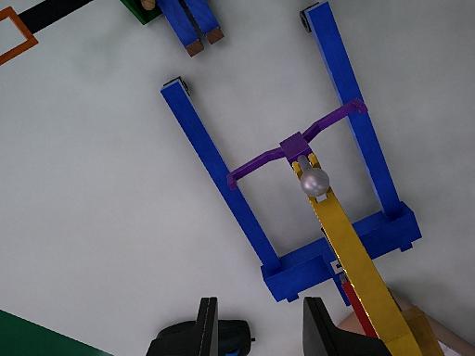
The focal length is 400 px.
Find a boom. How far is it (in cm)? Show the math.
Location: (402, 338)
Edges: (350, 283), (376, 268)
Size in the image = √((376 - 350)² + (283 - 268)²) = 30 px
True size ≈ 1.2 cm
Depth = focal length × true size / size in the image = 400 × 1.2 / 30 = 16.0 cm
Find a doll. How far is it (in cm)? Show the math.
Location: (174, 7)
Edges: (173, 29), (189, 19)
Size in the image = √((189 - 173)² + (29 - 19)²) = 19 px
True size ≈ 1.4 cm
Depth = focal length × true size / size in the image = 400 × 1.4 / 19 = 29.5 cm
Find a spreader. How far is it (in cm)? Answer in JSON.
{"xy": [297, 149], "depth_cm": 21.9}
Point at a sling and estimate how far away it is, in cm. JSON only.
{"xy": [34, 19], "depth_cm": 23.2}
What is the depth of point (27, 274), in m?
0.405
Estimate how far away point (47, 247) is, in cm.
39.4
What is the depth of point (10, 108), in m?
0.335
